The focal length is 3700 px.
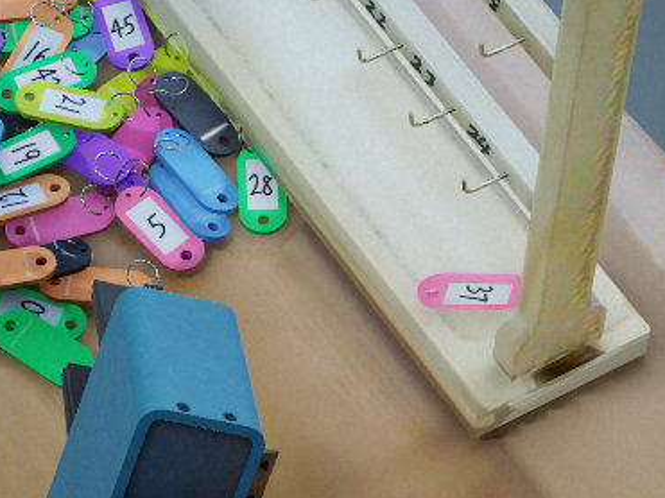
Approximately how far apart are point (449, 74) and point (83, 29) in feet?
0.729

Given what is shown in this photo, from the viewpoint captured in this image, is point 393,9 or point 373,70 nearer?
point 393,9

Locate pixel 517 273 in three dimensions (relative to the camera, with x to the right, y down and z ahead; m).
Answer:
(0.080, 0.010, 1.608)

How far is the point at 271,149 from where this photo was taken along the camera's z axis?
5.369 feet

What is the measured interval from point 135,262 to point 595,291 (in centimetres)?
20.1

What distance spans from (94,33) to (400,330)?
21.8 centimetres

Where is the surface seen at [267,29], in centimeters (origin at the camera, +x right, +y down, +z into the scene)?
(-2.9, -10.0, 168.3)

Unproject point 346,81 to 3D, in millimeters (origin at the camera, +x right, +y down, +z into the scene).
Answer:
(6, -76, 1667)

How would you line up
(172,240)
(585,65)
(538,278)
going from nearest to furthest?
1. (585,65)
2. (538,278)
3. (172,240)

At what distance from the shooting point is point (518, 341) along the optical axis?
5.080ft

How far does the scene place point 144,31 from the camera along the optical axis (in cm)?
168.9

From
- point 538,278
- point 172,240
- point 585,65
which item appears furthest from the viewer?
point 172,240

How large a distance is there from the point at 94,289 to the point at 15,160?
221 millimetres

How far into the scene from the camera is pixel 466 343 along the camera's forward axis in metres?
1.579

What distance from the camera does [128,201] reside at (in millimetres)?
1632

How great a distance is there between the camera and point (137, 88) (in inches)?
65.75

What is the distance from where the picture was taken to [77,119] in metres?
1.655

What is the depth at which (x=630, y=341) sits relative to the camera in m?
1.584

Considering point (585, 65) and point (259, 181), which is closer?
point (585, 65)

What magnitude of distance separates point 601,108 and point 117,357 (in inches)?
9.11

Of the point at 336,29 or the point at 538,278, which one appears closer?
the point at 538,278

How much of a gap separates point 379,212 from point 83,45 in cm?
16.9

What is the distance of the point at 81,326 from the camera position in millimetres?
1600
